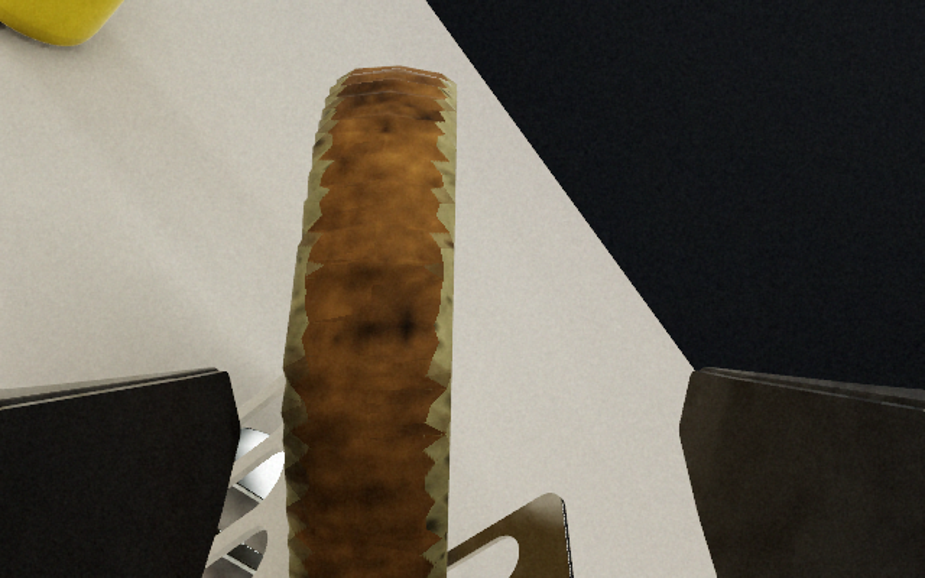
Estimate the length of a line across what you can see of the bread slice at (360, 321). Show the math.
True span ≈ 2.0 cm
Edges: (289, 320), (452, 323)
Span in pixels = √((452 - 289)² + (323 - 320)²) = 163 px
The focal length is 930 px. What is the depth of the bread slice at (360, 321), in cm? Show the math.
Distance = focal length × true span / span in pixels = 930 × 2.0 / 163 = 11.4 cm
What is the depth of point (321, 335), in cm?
11.3
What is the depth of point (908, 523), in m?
0.064
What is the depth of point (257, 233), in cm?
29.0
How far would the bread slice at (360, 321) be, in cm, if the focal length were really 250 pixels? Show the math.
Distance = focal length × true span / span in pixels = 250 × 2.0 / 163 = 3.1 cm
